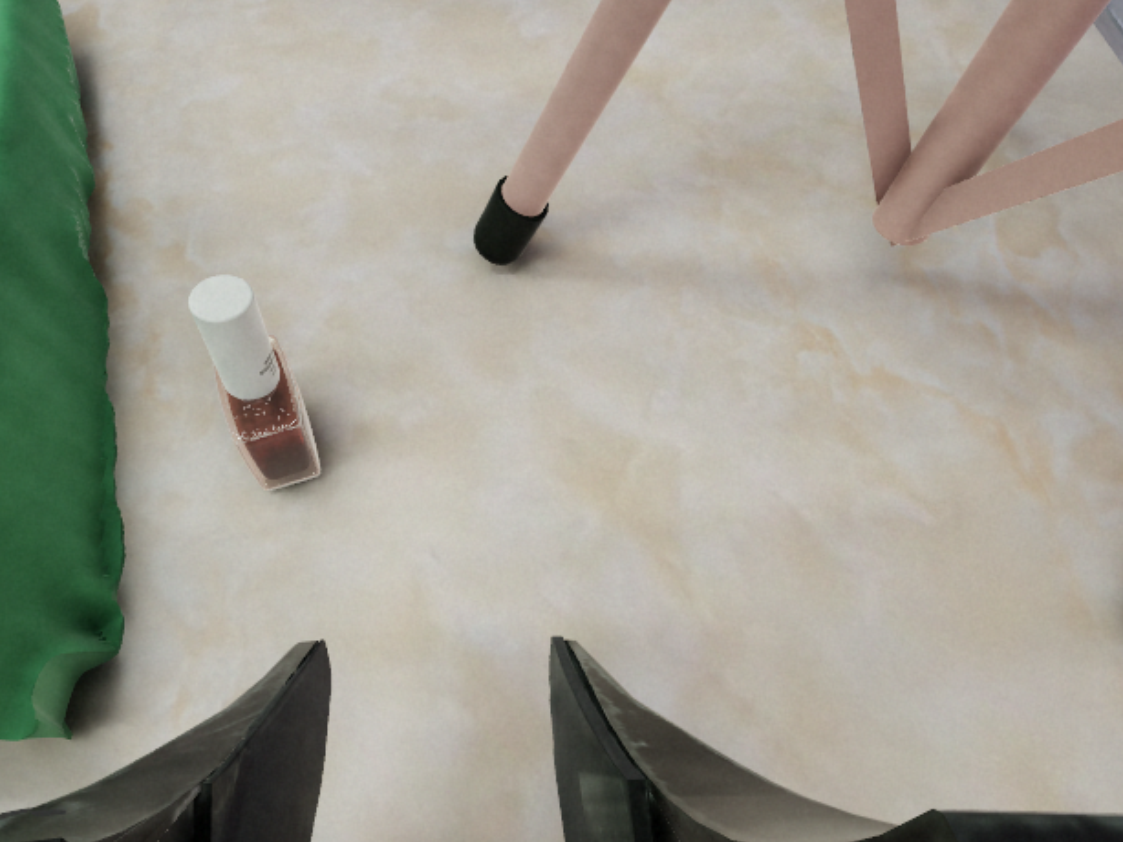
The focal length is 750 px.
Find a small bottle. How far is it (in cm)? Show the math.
Position in the image: (271, 451)
Edge pixels: (227, 427), (303, 401)
Size in the image = √((303 - 227)² + (427 - 401)²) = 80 px
Actual size ≈ 2.2 cm
Depth = focal length · actual size / size in the image = 750 · 2.2 / 80 = 20.6 cm
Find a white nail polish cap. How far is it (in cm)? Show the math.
Position in the image: (240, 335)
Edge pixels: (210, 276), (263, 395)
Size in the image = √((263 - 210)² + (395 - 276)²) = 130 px
Actual size ≈ 3.3 cm
Depth = focal length · actual size / size in the image = 750 · 3.3 / 130 = 19.0 cm
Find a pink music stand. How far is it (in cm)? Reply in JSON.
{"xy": [920, 202], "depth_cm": 22.3}
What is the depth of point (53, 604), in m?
0.191
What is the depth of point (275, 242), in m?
0.274
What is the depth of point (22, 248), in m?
0.219
